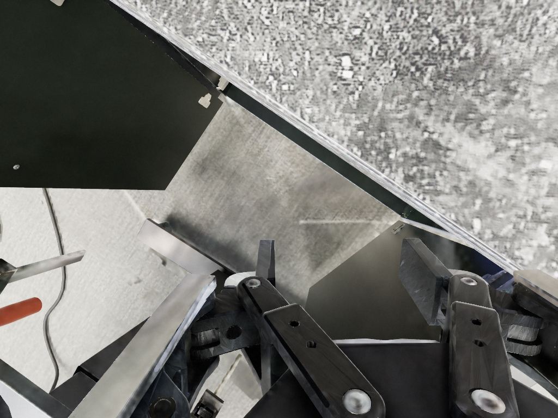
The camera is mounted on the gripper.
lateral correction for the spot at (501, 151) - Right by 10 centimeters.
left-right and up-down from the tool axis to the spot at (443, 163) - Right by 7 centimeters, up by 4 centimeters.
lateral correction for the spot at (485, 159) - Right by 9 centimeters.
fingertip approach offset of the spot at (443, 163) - 4 centimeters.
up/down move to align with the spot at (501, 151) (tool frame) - Up by 4 centimeters.
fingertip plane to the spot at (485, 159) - 4 centimeters.
